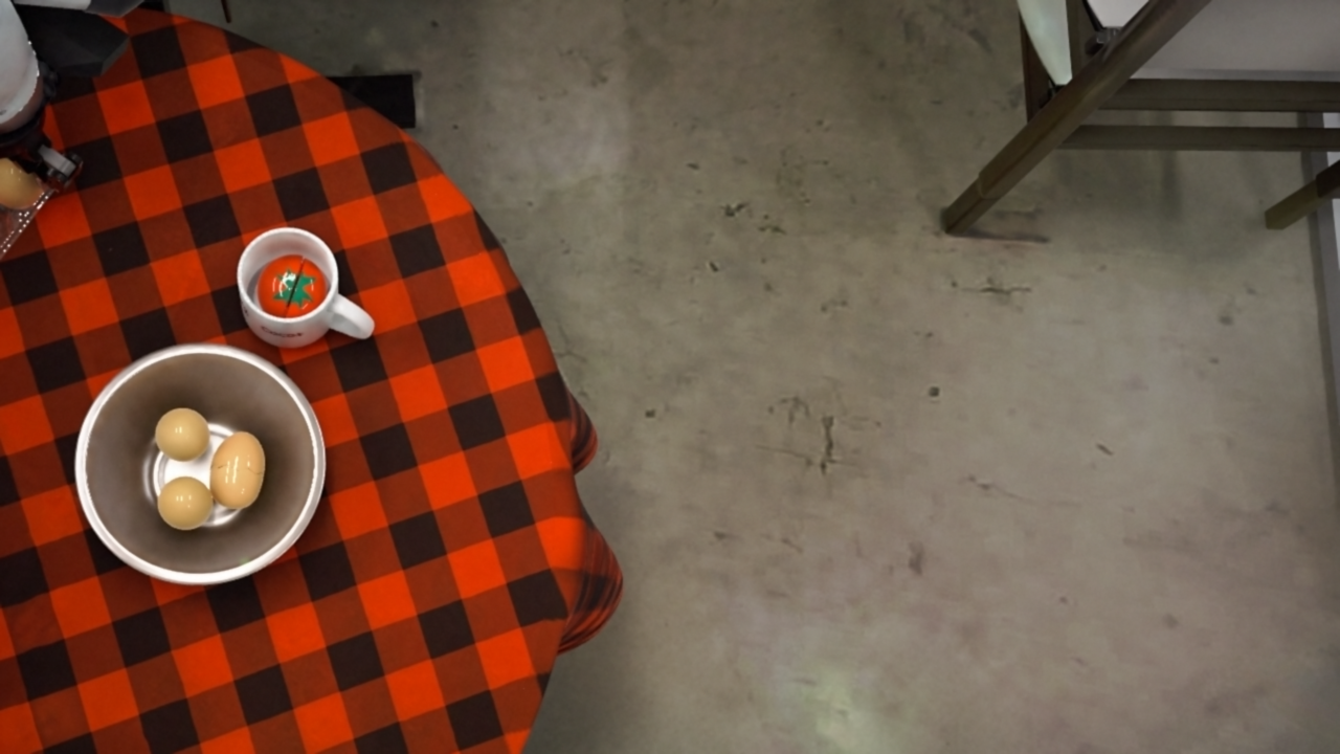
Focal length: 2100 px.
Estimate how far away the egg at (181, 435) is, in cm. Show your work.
True size ≈ 4.4 cm
Opposite edges: (156, 435), (210, 435)
Size in pixels = 210 − 156 = 54 px
Distance from the camera = focal length × true size / size in pixels = 2100 × 4.4 / 54 = 171.1 cm
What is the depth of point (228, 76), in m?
1.867
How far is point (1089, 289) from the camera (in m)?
2.748
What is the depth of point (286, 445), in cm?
178.3
